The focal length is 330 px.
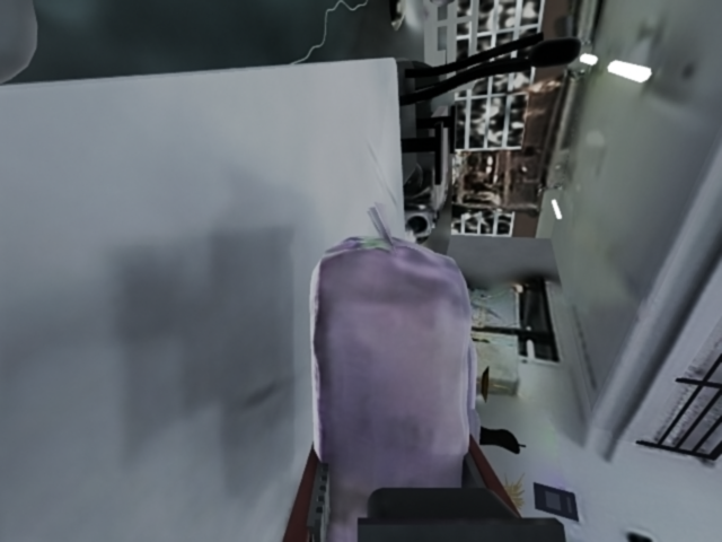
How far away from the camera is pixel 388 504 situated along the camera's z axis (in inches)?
2.05

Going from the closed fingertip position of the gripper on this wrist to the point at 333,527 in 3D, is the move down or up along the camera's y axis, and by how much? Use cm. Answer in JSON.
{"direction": "down", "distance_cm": 1.9}

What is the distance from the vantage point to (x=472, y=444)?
0.409 feet

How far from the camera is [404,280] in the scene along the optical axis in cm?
10.5

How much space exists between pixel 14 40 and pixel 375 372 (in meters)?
0.459

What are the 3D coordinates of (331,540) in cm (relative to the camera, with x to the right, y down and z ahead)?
(-1.1, 9.9, 12.0)

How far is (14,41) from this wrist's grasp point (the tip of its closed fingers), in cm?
47.9

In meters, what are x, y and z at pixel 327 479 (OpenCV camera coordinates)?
(-0.011, 0.071, 0.111)

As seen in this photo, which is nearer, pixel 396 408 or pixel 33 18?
pixel 396 408

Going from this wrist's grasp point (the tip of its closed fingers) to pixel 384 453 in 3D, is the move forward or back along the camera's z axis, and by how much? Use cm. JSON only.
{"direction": "back", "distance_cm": 2.1}

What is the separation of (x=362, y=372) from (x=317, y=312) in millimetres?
25

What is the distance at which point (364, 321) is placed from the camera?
106 millimetres

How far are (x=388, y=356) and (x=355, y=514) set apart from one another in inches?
2.36

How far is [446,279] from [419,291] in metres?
0.010

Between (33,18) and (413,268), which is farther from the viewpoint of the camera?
(33,18)

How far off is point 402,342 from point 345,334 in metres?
0.019

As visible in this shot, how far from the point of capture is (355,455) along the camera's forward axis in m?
0.112

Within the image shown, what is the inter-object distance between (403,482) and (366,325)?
5.9cm

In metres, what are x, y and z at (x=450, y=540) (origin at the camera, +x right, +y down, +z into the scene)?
(0.012, 0.035, 0.042)

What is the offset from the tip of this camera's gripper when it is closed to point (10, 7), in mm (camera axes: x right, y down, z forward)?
(-335, -317, 166)

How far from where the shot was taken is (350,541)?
118 millimetres

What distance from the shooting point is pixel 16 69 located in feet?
1.033

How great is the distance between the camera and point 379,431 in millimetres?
110

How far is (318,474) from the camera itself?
0.359ft

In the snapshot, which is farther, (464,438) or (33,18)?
(33,18)
